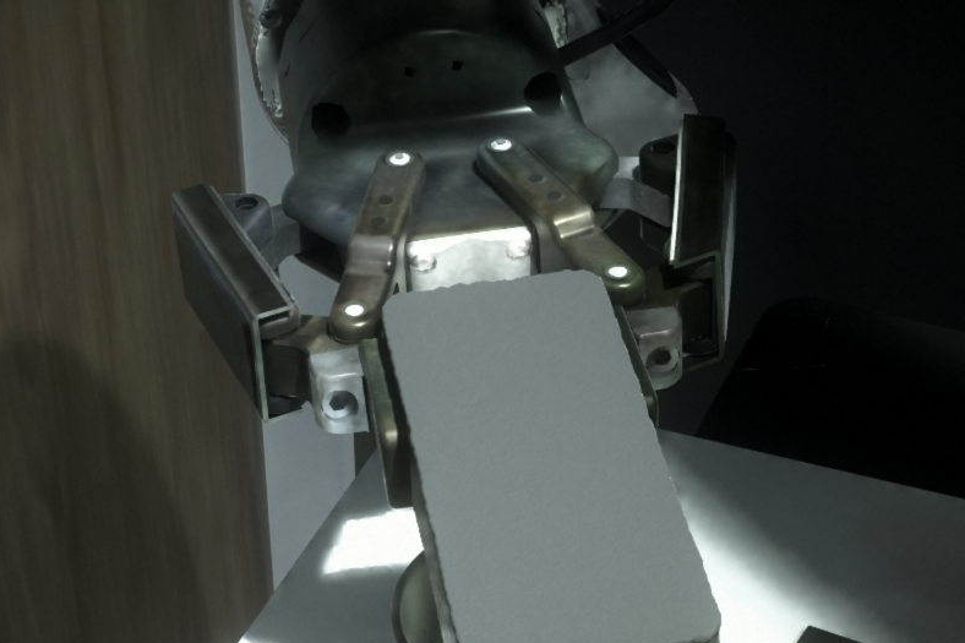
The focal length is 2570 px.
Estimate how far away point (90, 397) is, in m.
1.435
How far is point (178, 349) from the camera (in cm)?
152.1
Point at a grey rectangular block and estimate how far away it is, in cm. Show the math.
Pixel: (536, 488)
Edge pixels: (421, 543), (674, 487)
Size in pixels = √((674 − 421)² + (543 − 487)²) = 259 px
True size ≈ 5.4 cm
Depth = focal length × true size / size in pixels = 2570 × 5.4 / 259 = 53.6 cm
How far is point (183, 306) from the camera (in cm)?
151.1
